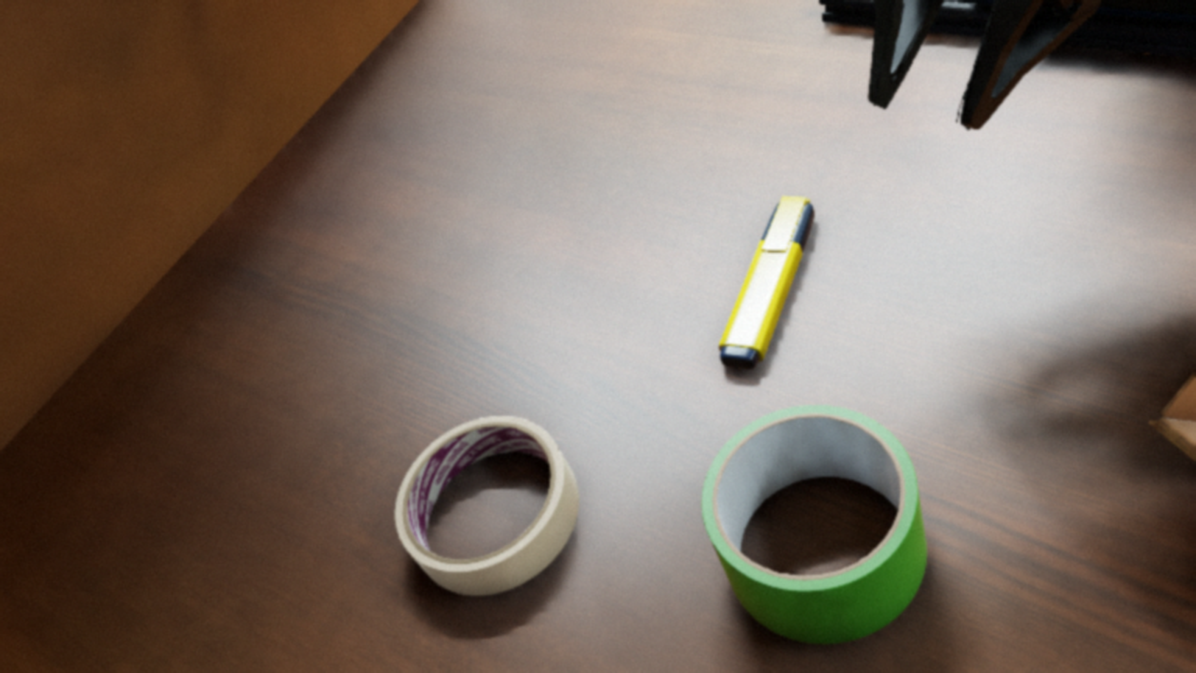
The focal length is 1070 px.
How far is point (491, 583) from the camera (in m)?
0.511
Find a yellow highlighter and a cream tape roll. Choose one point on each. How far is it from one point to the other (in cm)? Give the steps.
Yellow highlighter: at (768, 295), depth ≈ 57.0 cm
Cream tape roll: at (534, 440), depth ≈ 54.2 cm
Gap across the image ≈ 14.4 cm
Depth gap = 57.0 − 54.2 = 2.8 cm
Total distance = √(gap across the image² + depth gap²) = √(14.4² + 2.8²) = 14.7 cm
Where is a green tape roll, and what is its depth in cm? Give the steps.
Location: (847, 592)
Edge pixels: (771, 413), (870, 633)
Size in pixels = √((870 − 771)² + (633 − 413)²) = 241 px
Physical size ≈ 10.1 cm
Depth = focal length × physical size / size in pixels = 1070 × 10.1 / 241 = 44.8 cm
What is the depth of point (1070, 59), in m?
0.634
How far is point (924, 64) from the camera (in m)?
0.671
